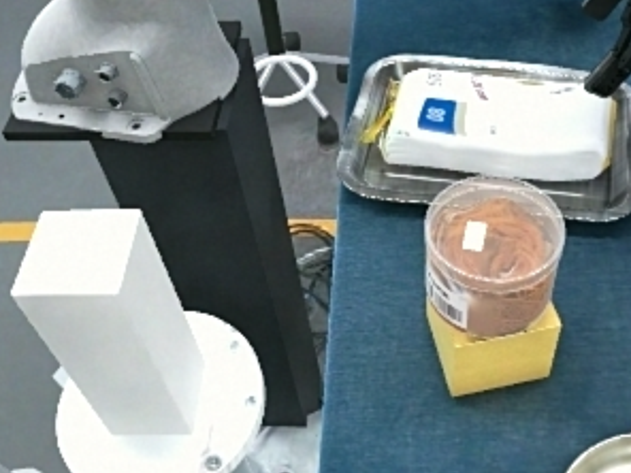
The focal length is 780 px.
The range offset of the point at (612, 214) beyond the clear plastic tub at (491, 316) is 0.131 m.
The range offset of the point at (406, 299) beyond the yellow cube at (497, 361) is 0.082 m.
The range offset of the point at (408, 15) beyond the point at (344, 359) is 0.247 m.
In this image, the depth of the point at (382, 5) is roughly 0.831 m.
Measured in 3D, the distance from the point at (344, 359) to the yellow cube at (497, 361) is 0.114 m.
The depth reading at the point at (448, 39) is 0.783 m.
